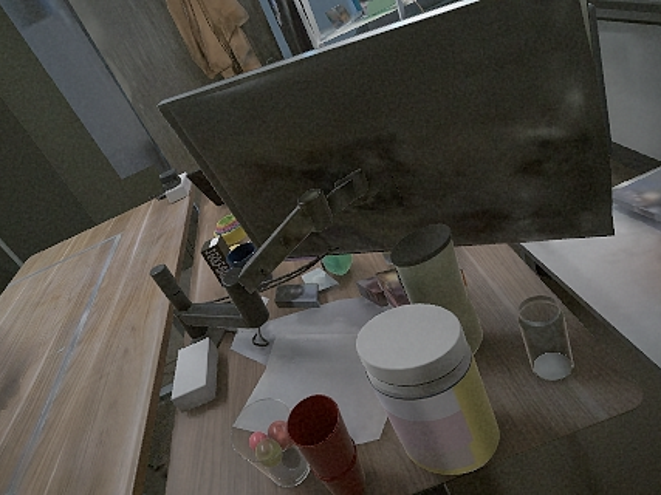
the white small box at (186, 396) distance to camera (millimetres) = 910
depth excess of the red cup at (311, 426) over the canister at (393, 355) (millimetres) = 116
pixel (123, 435) depth value (millimetres) = 861
the red cup at (311, 426) → the small clear jar at (550, 322) length (millimetres) = 335
depth of the paper at (344, 319) (millimetres) = 966
camera-to-pixel (154, 356) distance (millimetres) = 1026
the dark grey block at (313, 296) to the canister at (393, 355) straight line (millimetres) = 489
